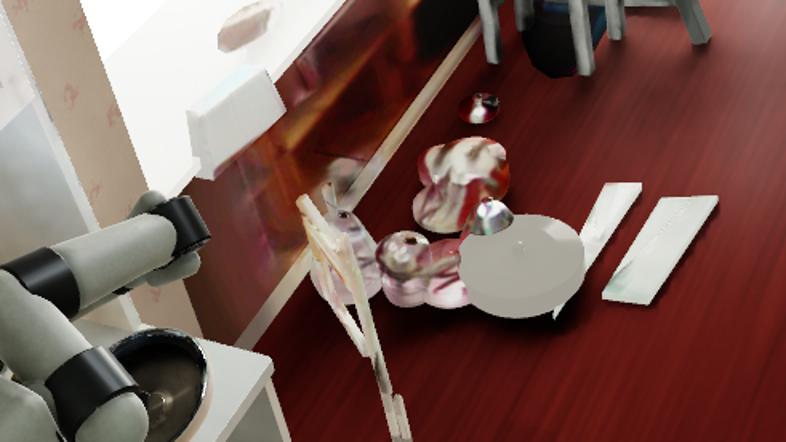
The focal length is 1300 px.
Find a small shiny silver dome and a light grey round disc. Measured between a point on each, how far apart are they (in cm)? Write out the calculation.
Small shiny silver dome: at (489, 208), depth ≈ 329.8 cm
Light grey round disc: at (501, 269), depth ≈ 318.5 cm
Offset across the image ≈ 15.7 cm
Depth offset = 329.8 − 318.5 = 11.3 cm
Straight-line distance = √(offset across the image² + depth offset²) = √(15.7² + 11.3²) = 19.3 cm
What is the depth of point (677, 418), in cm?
284.2
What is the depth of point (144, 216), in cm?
156.5
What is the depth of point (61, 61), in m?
2.471
